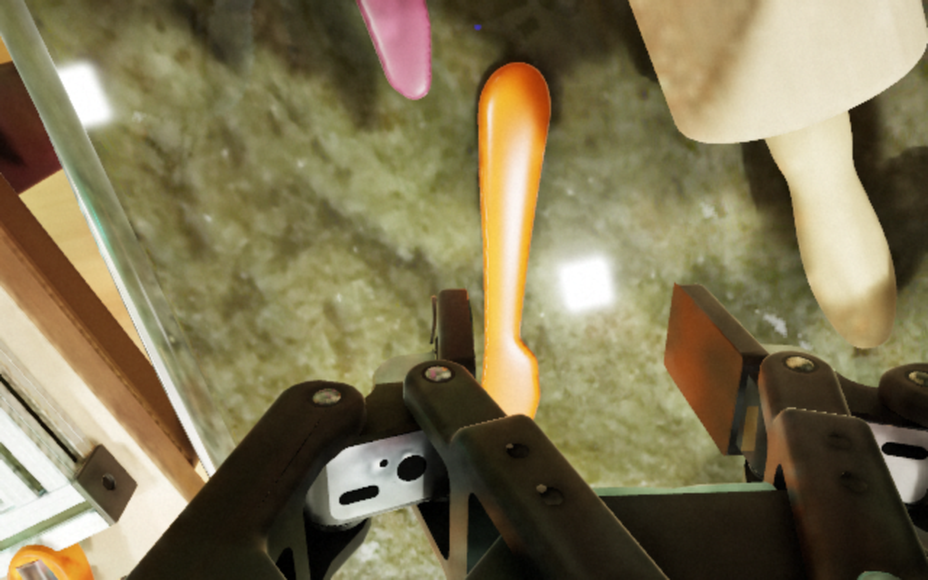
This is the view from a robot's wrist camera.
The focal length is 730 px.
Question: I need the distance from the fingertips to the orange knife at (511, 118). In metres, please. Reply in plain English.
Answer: About 0.078 metres straight-line.

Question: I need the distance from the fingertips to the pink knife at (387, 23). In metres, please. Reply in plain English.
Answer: About 0.106 metres straight-line.

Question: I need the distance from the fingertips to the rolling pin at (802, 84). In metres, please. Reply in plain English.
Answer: About 0.077 metres straight-line.

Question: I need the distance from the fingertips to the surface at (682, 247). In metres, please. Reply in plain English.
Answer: About 0.097 metres straight-line.

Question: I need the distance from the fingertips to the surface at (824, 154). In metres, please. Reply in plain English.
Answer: About 0.088 metres straight-line.

